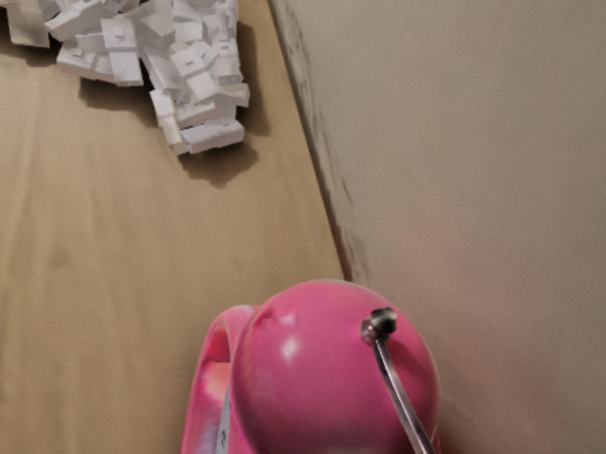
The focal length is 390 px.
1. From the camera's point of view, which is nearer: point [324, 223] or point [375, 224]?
Point [375, 224]
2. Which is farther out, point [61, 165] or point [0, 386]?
Point [61, 165]
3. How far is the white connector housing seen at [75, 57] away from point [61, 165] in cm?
4.8 cm
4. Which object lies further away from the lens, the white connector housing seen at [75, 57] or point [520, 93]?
The white connector housing seen at [75, 57]
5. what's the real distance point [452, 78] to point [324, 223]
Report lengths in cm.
11.0 cm
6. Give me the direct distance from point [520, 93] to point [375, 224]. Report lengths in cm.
9.2 cm
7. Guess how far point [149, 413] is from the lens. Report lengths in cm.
16.6 cm
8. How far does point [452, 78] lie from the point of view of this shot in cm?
10.4 cm
